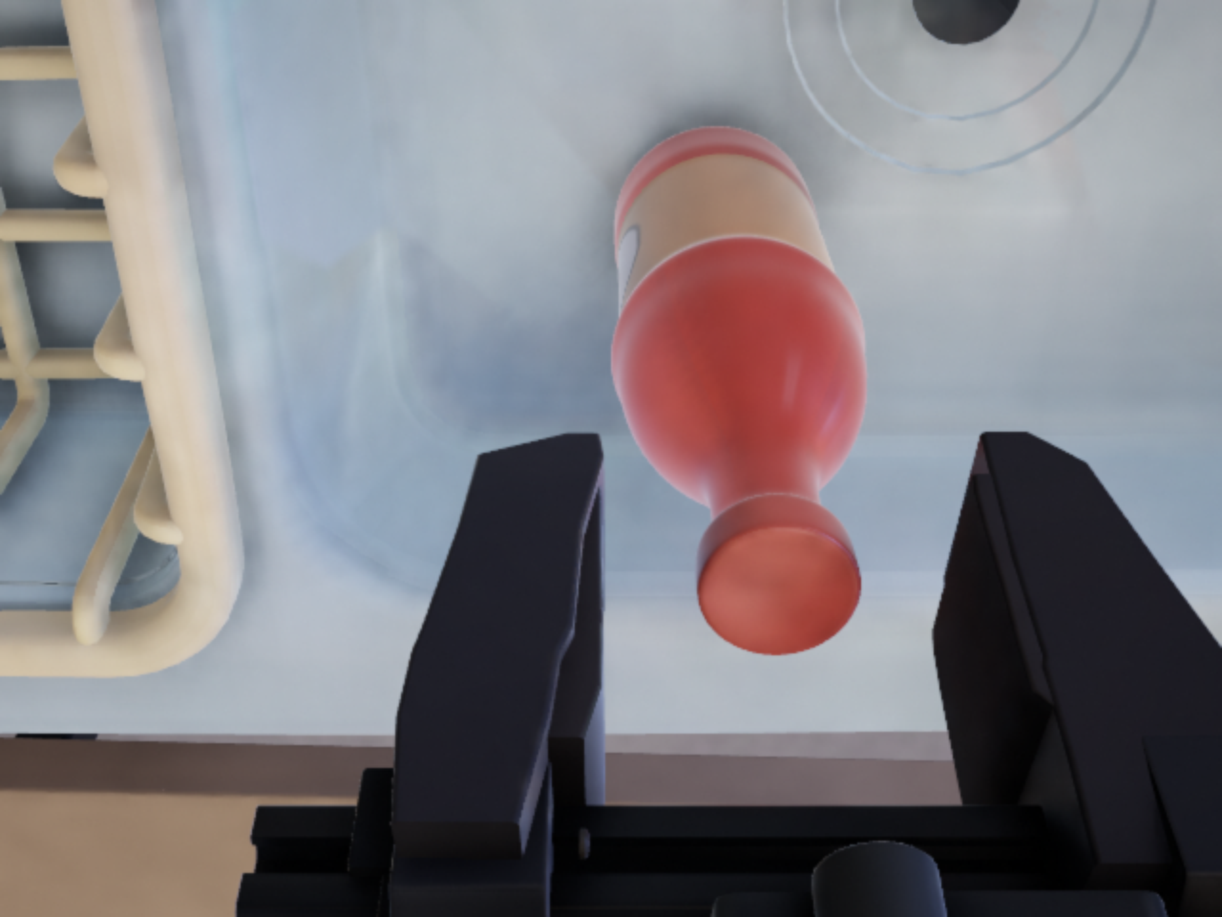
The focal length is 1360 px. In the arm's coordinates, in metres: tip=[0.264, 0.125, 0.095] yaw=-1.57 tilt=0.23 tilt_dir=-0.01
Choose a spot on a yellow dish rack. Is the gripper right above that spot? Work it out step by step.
Yellow dish rack: at (146, 159)
Spot straight below the gripper: (710, 212)
Error right in the picture ≈ -0.073 m
Error up in the picture ≈ 0.029 m
Picture right, in the arm's axes = (cos(yaw), sin(yaw)) = (cos(-1.57), sin(-1.57)) = (0.001, -1.000)
Picture up, in the arm's axes = (-sin(yaw), cos(yaw)) = (1.000, 0.001)
Move = error right * picture right + error up * picture up = -0.073 * (0.001, -1.000) + 0.029 * (1.000, 0.001) = (0.029, 0.073) m
Goal = tip + move = (0.264, 0.125) + (0.029, 0.073) = (0.293, 0.198) m
Distance to move = sqrt(0.029^2 + 0.073^2) = 0.079 m
Lined up (within 0.02 m)? 0.079 >= 0.02, so no
